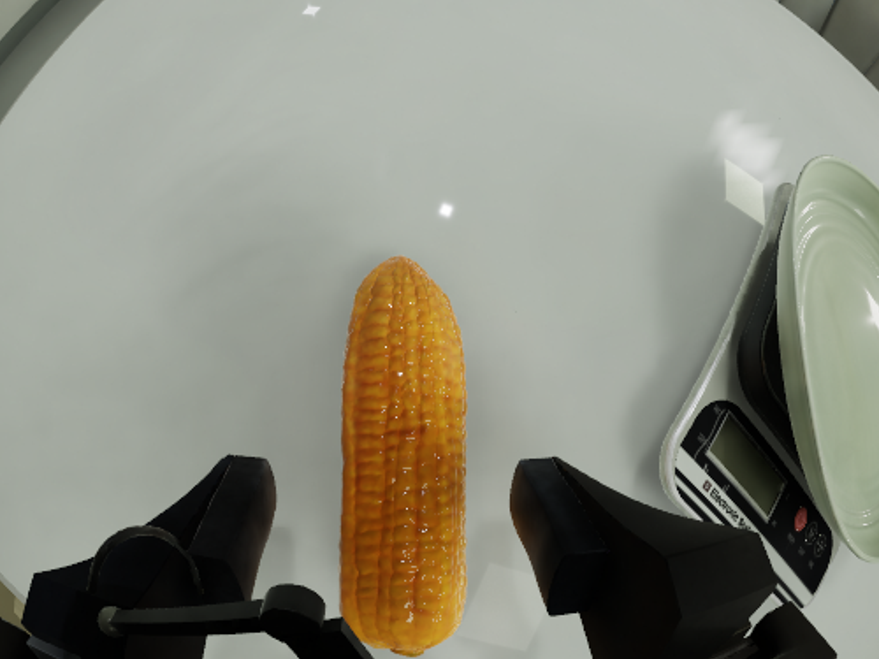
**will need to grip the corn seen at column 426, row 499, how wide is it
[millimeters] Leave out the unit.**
36

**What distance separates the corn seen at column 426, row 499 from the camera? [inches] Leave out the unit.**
4

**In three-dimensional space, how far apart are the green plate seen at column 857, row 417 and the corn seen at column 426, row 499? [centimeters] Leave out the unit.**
20

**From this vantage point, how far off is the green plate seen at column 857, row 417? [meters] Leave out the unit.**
0.11

